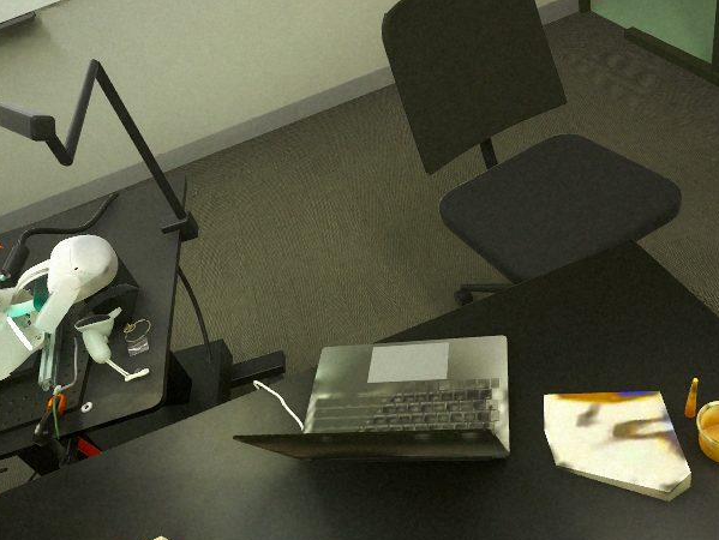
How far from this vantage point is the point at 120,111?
129.6 centimetres

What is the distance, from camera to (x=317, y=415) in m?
1.00

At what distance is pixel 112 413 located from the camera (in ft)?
3.64

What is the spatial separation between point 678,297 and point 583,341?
164mm

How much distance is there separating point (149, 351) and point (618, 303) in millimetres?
811

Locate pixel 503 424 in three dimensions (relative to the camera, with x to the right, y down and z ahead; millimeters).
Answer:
(198, 212, 908)

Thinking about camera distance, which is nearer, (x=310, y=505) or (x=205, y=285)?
(x=310, y=505)

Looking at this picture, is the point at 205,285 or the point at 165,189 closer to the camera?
the point at 165,189

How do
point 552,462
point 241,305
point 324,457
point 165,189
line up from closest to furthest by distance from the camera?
point 552,462
point 324,457
point 165,189
point 241,305

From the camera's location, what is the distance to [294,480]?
3.095 feet

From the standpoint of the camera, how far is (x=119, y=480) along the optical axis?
1.03 m

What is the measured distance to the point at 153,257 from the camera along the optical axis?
4.673 feet

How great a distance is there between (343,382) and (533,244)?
719 millimetres

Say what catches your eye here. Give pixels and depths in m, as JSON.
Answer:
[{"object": "white irregular slab", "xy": [647, 453], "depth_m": 0.809}, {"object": "chair", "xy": [463, 76], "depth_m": 1.716}, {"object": "grey laptop", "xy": [444, 420], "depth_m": 0.936}, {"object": "white hand control", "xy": [90, 331], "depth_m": 1.179}]

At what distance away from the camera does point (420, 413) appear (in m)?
0.96

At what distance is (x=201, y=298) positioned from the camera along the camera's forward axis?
2.52 metres

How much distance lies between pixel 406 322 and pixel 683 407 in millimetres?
1302

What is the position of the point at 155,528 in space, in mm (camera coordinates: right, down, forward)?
(-293, 371, 946)
